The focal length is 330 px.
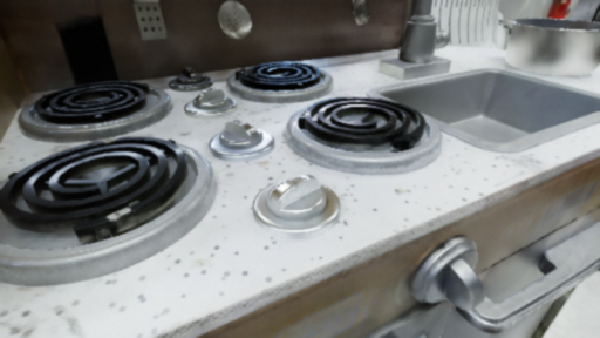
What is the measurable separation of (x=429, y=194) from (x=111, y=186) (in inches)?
8.05

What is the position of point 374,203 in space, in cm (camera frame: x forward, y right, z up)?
(20.7, 4.7, -2.2)

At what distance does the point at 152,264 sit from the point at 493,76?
514 mm

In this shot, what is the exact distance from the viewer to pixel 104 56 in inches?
15.80

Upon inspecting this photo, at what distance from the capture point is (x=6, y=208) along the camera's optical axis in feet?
0.562

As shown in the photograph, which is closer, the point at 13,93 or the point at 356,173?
the point at 356,173

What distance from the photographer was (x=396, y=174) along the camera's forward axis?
237 mm

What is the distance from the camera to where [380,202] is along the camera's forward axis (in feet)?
0.683

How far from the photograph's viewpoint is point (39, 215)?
16.7 centimetres

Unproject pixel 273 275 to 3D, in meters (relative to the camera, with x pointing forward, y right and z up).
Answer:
(0.158, -0.013, -0.051)

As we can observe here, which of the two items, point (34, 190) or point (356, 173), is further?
point (356, 173)

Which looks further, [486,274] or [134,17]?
[134,17]

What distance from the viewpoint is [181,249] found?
0.564 feet

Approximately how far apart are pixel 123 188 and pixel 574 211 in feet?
1.351

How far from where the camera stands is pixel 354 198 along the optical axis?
21.1cm

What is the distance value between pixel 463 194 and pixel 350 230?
0.286ft

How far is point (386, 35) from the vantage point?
589 millimetres
